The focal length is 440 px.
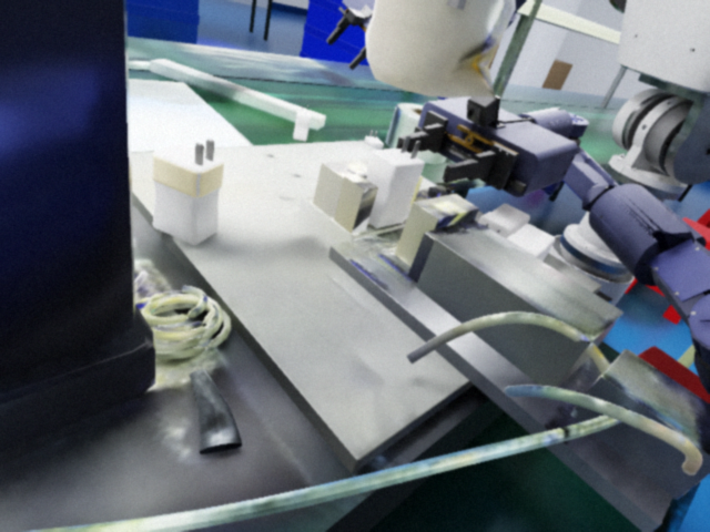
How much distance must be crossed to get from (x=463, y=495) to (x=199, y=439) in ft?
0.68

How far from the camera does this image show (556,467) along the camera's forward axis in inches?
14.67

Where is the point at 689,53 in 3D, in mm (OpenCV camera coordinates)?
(446, -283, 589)

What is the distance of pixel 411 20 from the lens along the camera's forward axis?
0.31 metres

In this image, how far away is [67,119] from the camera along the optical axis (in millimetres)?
158

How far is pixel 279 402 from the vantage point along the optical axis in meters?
0.26

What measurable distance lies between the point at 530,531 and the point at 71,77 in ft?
1.25

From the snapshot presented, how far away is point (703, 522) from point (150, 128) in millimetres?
1926

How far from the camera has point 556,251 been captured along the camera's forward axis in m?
0.86

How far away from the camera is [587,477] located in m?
0.25

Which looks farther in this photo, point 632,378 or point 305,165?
point 305,165

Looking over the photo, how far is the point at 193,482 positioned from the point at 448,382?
0.16 meters

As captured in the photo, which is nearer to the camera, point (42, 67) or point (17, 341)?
point (42, 67)

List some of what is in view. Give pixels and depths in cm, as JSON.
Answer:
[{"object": "pale yellow coiled cord", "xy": [186, 300], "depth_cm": 29.2}, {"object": "air hose", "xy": [178, 519], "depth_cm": 16.2}]

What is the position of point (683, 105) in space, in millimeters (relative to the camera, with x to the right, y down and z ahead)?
(504, -245, 676)

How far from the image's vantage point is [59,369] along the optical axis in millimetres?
207

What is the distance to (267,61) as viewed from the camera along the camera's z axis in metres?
1.72

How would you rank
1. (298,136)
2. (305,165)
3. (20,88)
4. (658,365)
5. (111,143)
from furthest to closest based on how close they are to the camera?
(658,365) → (298,136) → (305,165) → (111,143) → (20,88)
